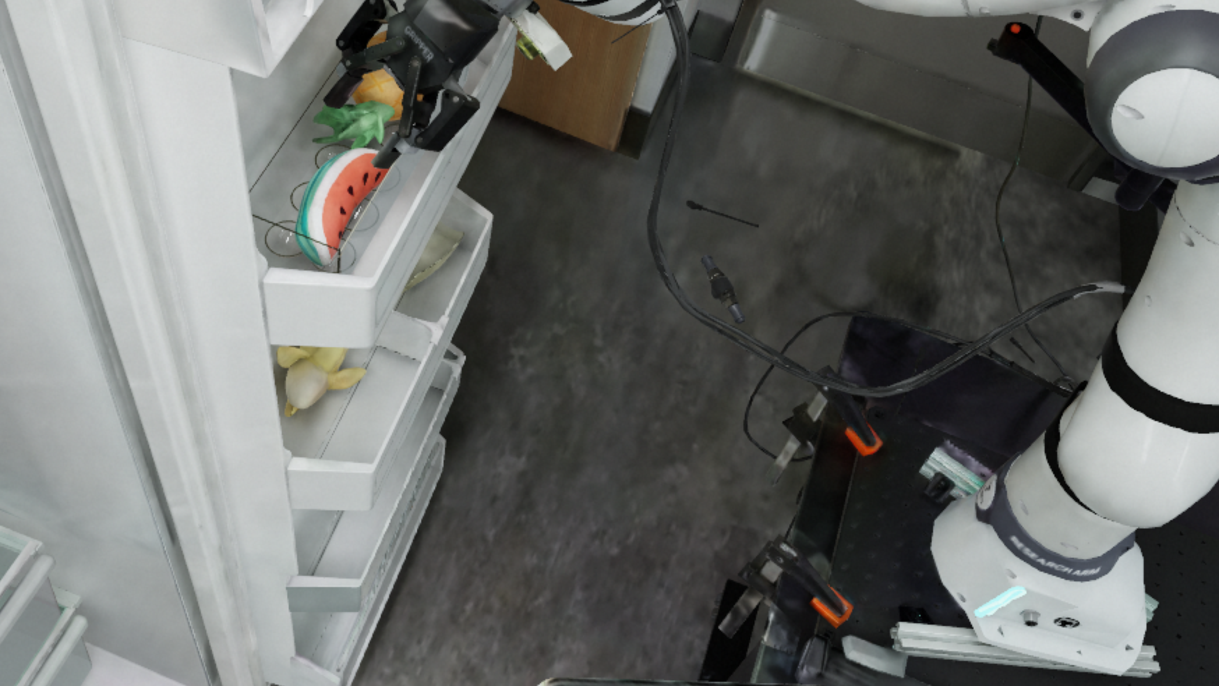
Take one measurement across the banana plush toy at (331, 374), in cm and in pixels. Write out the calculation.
Actual span ~ 9.4 cm
Endpoints: (286, 381), (365, 370)
Span in the image = sqrt((365 - 286)**2 + (381 - 370)**2) = 80 px
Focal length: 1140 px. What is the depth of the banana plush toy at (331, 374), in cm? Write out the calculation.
Depth = focal length * actual span / span in the image = 1140 * 9.4 / 80 = 133.9 cm
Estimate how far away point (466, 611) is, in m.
2.097
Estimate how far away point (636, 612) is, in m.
2.146
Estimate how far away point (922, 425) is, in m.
1.322
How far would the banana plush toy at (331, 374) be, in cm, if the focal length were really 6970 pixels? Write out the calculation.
Depth = focal length * actual span / span in the image = 6970 * 9.4 / 80 = 819.0 cm
